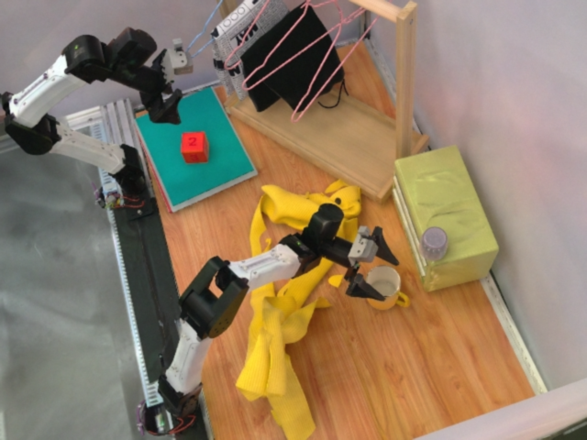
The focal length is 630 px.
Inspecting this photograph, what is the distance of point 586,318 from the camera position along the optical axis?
3.729ft

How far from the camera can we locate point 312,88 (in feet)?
5.300

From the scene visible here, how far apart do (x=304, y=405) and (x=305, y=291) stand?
277 millimetres

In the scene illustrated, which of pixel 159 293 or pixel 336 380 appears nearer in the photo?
pixel 336 380

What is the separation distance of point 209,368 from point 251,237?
0.345 m

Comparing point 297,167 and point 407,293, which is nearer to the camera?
point 407,293

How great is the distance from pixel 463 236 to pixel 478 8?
1.567ft

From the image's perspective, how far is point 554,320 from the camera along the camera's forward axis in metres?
1.286

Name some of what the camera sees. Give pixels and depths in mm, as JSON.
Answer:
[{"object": "small jar", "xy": [425, 252], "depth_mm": 1343}, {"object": "green drawer box", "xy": [420, 201], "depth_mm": 1433}, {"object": "yellow trousers", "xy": [279, 314], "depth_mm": 1257}]

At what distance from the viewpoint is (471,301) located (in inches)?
59.05

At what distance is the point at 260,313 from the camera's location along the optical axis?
1445 mm

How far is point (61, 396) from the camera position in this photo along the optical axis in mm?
1496

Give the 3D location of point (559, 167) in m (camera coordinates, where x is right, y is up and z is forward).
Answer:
(0.450, 0.089, 1.071)

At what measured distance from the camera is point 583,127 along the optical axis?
0.947m

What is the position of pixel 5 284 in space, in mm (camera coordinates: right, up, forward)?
(-746, -167, 1640)

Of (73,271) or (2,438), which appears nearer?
(2,438)

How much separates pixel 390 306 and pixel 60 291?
0.832m

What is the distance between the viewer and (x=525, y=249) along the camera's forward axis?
4.421ft
